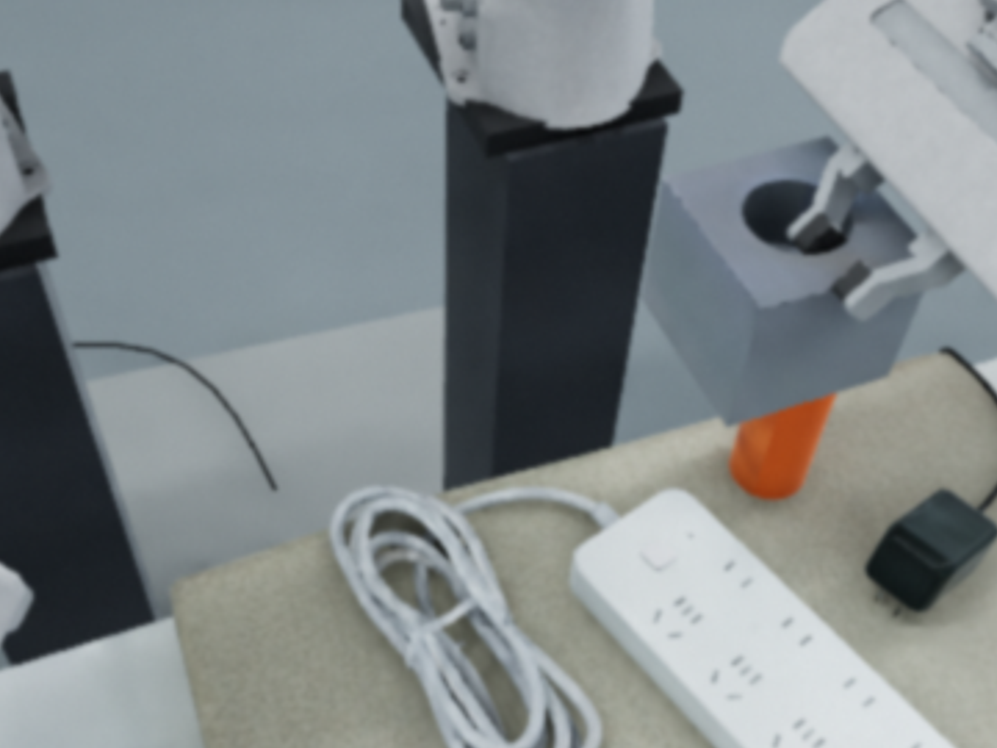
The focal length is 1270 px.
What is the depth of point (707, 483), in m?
0.745
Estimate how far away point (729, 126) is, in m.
2.246
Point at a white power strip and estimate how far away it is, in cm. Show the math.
Pixel: (776, 680)
Edges: (702, 734), (818, 618)
Apparent span = √((818 - 702)² + (734 - 618)²) = 164 px
Actual span ≈ 8.6 cm
Distance from the camera = focal length × actual span / apparent span = 1270 × 8.6 / 164 = 66.6 cm
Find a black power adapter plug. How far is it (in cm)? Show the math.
Pixel: (920, 558)
Edges: (894, 521), (958, 584)
Apparent span = √((958 - 894)² + (584 - 521)²) = 90 px
Actual span ≈ 4.8 cm
Distance from the camera = focal length × actual span / apparent span = 1270 × 4.8 / 90 = 67.7 cm
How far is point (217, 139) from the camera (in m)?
2.173
